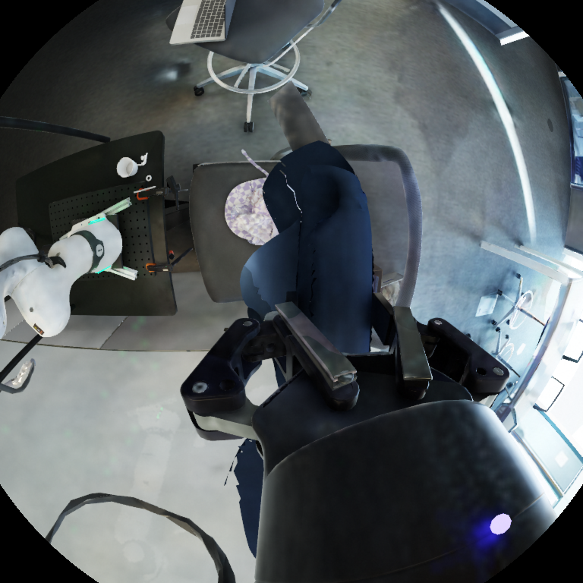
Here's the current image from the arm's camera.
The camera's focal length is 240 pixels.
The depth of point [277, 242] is 0.227 m.
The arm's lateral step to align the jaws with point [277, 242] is 0.045 m to the left.
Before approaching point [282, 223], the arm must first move 0.045 m to the left and 0.041 m up.
